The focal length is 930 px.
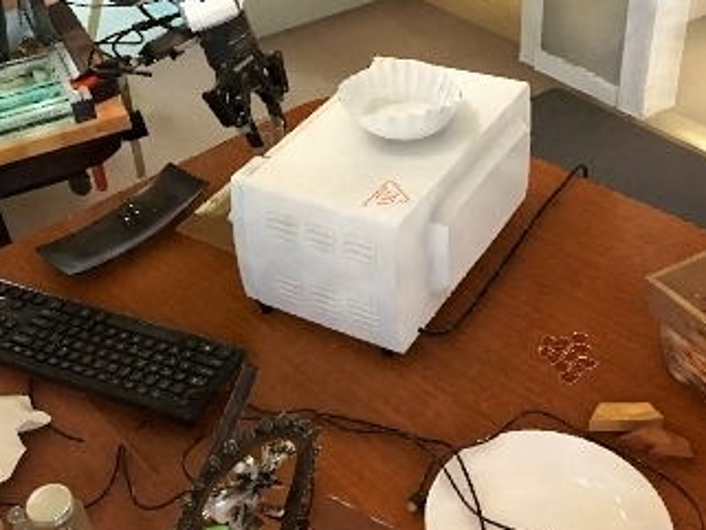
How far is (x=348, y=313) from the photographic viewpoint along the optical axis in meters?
1.092

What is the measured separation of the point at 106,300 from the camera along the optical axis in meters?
1.235

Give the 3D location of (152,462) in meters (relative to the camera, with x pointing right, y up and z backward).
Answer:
(-0.218, -0.215, -1.008)

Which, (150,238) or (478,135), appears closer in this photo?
(478,135)

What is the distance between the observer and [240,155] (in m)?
1.516

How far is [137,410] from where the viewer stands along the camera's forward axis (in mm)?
1056

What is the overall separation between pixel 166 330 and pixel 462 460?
40.9cm

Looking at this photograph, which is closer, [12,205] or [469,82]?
[469,82]

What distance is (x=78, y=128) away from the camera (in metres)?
1.546

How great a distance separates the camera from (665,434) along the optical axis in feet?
3.270

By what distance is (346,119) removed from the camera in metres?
1.169

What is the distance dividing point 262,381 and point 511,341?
0.297 m

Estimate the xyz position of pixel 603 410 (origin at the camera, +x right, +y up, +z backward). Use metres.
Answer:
(0.260, -0.151, -1.017)

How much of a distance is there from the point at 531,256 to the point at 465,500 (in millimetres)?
438

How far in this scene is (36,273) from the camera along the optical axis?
129.1cm

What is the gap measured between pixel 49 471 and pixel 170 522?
16.1 cm

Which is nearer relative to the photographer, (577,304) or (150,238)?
(577,304)

